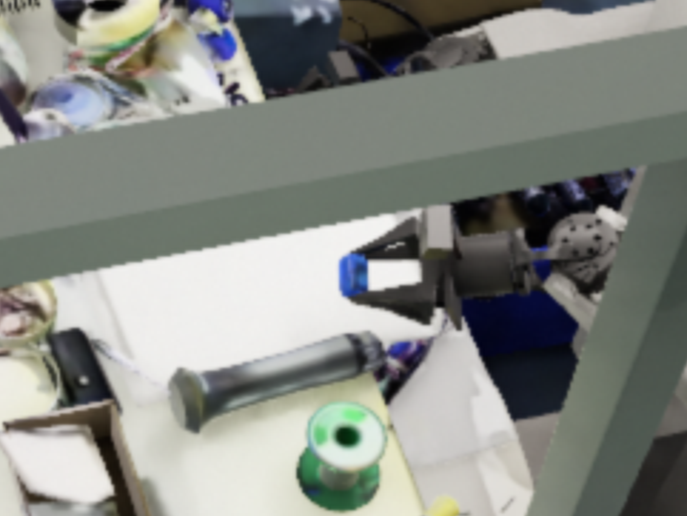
Prompt: Camera distance of point (500, 81) in metres? Format: JSON
Response: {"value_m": 0.70}

Prompt: From the camera's viewpoint, is the dark grey cylinder at pixel (226, 389) closer in than the folded white sheet at pixel (454, 397)? Format: JSON
Response: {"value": true}

Prompt: Give the depth of the small carton at pixel (92, 497) relative to the camera. Answer in metres. Format: JSON
Response: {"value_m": 1.35}

Prompt: What's the distance from my viewpoint to point (163, 326) in metres? Format: JSON
Response: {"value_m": 1.54}

Prompt: Can you tell if point (257, 297) is more than 3 m away from the camera? Format: JSON
Response: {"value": false}

Prompt: Which object, point (38, 64) or point (52, 383), has more distance to the camera? Format: JSON
Response: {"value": "point (38, 64)"}

